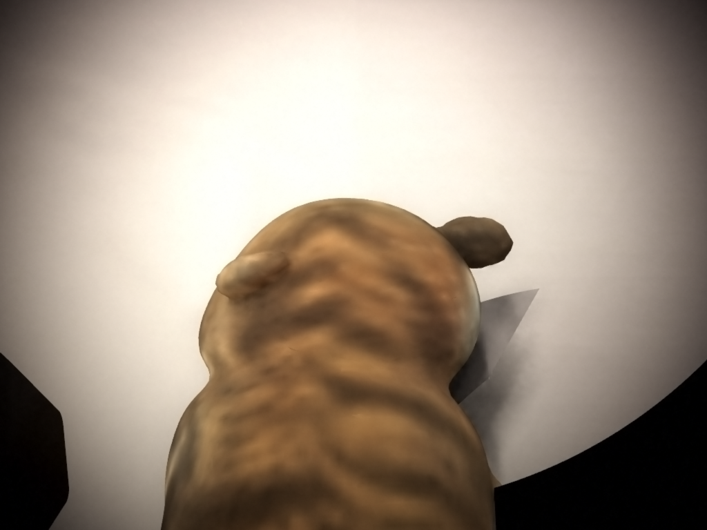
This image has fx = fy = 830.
the spot at x=286, y=32 camera depth = 11.0 inches
depth reading for the spot at x=74, y=473 = 7.7 inches
the spot at x=456, y=261 or the spot at x=349, y=80 in front = The spot at x=456, y=261
distance camera to the spot at x=575, y=349 = 8.4 inches
the spot at x=88, y=306 depth from viewpoint = 8.7 inches
